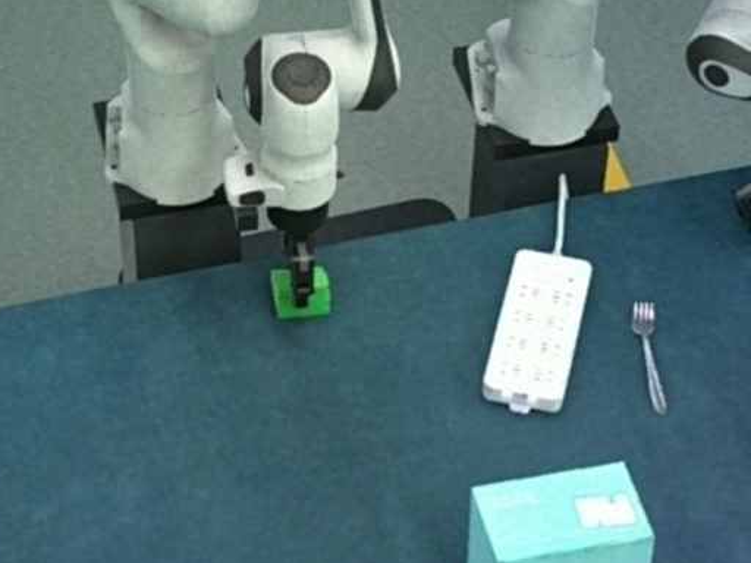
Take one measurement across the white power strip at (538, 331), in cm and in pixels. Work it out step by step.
Real size ≈ 9.6 cm
Edge pixels: (498, 322), (576, 341)
Apparent size = sqrt((576 - 498)^2 + (341 - 322)^2) = 80 px
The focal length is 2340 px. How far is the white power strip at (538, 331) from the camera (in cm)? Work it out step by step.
Depth = focal length * real size / apparent size = 2340 * 9.6 / 80 = 280.8 cm
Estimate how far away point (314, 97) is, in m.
2.625
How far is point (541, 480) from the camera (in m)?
2.473
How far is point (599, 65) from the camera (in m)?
3.057
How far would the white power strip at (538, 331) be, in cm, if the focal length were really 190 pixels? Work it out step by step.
Depth = focal length * real size / apparent size = 190 * 9.6 / 80 = 22.8 cm
